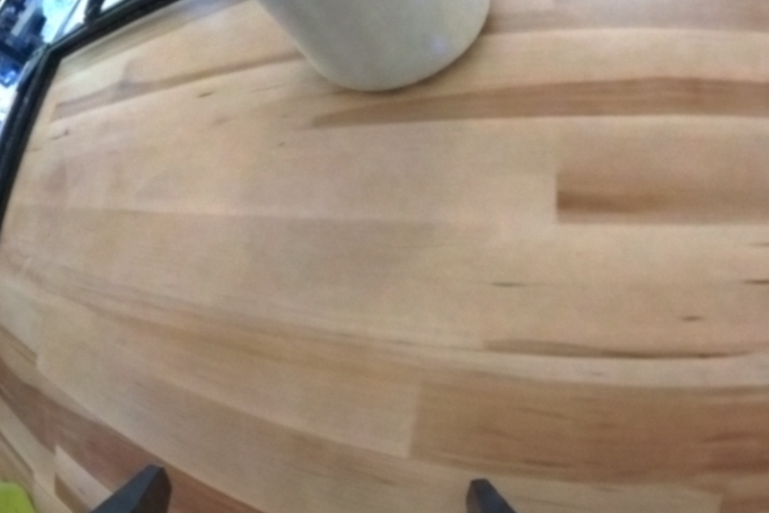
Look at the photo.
What tool-frame translation puts the tip on pixel (576,116)? Use a full sentence. -> The gripper-frame move from the fingertips to pixel (576,116) is 3.8 inches right, 3.6 inches up and 3.4 inches forward.
In the wrist camera's image, what's the vertical gap between pixel (375,114) and the gripper's pointing direction? Use a full sentence. -> The up/down offset of pixel (375,114) from the tool axis, in the gripper frame, is 3.4 inches up.
Does the end effector have to travel left to line up with pixel (375,114)? Answer yes or no. -> no
Along the gripper's pointing direction, how far is the fingertip plane from pixel (375,114)? Use a full sentence. -> Looking down the gripper's axis, the fingertips are behind pixel (375,114) by 4.9 inches.
